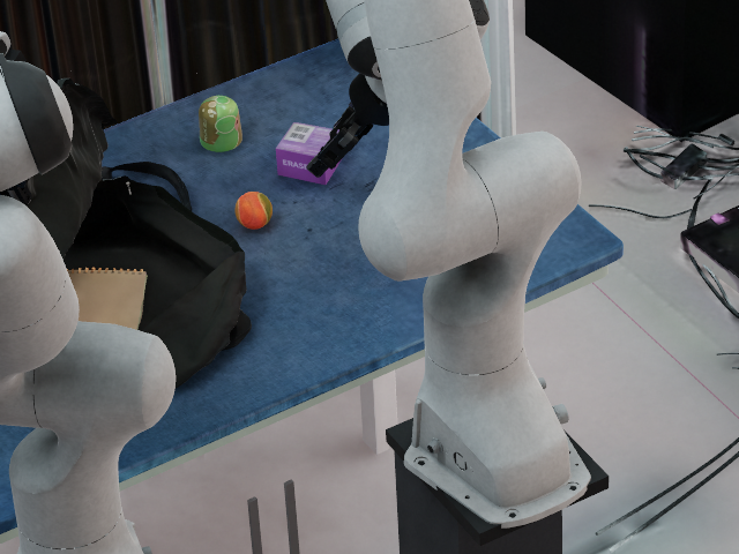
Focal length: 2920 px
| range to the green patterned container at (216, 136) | 3.77 m. |
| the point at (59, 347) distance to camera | 2.80 m. |
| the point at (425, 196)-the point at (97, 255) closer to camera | The point at (425, 196). |
